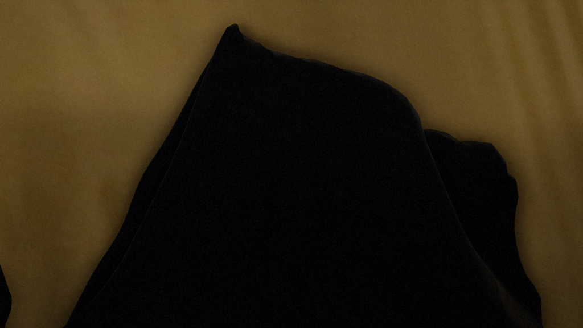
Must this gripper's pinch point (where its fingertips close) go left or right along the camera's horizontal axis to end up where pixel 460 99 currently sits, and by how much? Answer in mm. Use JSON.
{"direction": "right", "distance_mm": 31}

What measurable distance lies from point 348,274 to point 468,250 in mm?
20

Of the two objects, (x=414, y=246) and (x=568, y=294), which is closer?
(x=414, y=246)

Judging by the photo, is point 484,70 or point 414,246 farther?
point 484,70

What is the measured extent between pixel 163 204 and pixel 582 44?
9.3 cm

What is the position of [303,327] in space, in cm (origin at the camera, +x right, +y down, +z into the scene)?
(0.2, 2.6, 8.0)

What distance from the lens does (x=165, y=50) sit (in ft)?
0.351

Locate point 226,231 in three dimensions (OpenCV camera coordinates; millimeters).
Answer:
(-11, 12, 87)

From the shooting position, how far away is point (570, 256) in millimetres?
104

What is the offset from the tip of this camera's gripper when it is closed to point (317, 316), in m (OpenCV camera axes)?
(-0.001, 0.008, 0.001)

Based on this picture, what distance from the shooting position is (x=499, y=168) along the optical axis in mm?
98

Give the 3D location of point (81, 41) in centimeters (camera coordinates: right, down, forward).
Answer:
(-4.4, -2.6, 10.7)

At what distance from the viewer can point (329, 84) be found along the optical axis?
0.085 meters

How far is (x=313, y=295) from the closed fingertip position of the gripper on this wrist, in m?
0.005

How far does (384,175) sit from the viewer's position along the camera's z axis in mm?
79

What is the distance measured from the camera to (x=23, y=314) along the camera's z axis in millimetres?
104

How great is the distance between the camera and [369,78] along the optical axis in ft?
0.288

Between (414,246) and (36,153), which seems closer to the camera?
(414,246)

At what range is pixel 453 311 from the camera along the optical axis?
0.075 meters

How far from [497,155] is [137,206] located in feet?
0.237

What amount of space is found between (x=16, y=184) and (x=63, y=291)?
0.024 meters

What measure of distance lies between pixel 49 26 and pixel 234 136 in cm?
5.2

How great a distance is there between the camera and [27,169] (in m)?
0.105

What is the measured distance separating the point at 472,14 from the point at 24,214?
10.3 cm
